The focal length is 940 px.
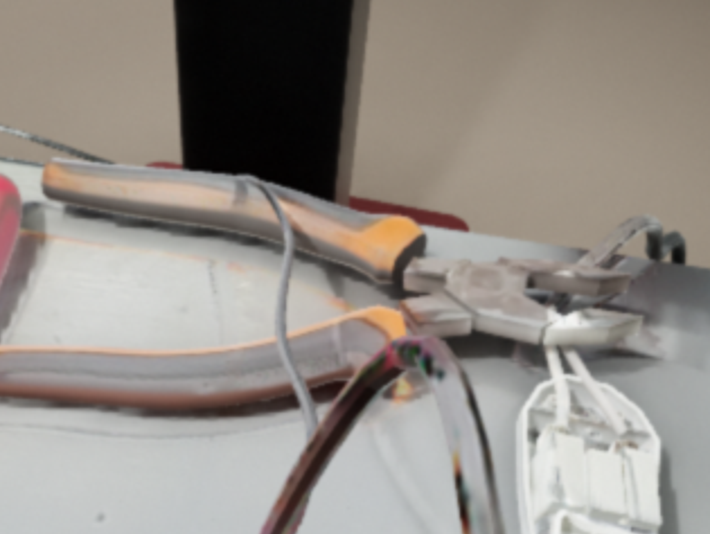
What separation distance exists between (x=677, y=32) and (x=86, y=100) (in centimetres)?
113.5

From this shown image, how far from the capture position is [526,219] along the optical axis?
1400mm

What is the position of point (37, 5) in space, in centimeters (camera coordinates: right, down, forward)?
(-56.4, -46.5, 170.2)

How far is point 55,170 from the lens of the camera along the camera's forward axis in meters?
0.33

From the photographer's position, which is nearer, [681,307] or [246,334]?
[246,334]

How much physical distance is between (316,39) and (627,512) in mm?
636

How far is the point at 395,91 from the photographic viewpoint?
1.61 metres

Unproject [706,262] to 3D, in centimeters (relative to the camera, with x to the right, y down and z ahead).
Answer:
(51.8, -0.7, 136.7)

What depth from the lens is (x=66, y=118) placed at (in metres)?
1.48

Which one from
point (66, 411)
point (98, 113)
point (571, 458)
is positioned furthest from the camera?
point (98, 113)

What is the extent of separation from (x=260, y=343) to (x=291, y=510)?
0.630 ft

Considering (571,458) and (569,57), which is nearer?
(571,458)

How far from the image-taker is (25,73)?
1.55 metres

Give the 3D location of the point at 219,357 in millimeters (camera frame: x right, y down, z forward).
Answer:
(-39, 26, 276)

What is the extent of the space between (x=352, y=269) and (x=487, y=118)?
4.236 feet

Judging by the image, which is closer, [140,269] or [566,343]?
[566,343]

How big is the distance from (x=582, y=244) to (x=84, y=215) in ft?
3.67

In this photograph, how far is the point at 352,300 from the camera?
0.32 m

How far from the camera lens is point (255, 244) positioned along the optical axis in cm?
33.8

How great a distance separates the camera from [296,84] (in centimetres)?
85.3

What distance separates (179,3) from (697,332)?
24.33 inches

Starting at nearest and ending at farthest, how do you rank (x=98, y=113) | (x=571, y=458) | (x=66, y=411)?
(x=571, y=458) → (x=66, y=411) → (x=98, y=113)

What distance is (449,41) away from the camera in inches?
68.70
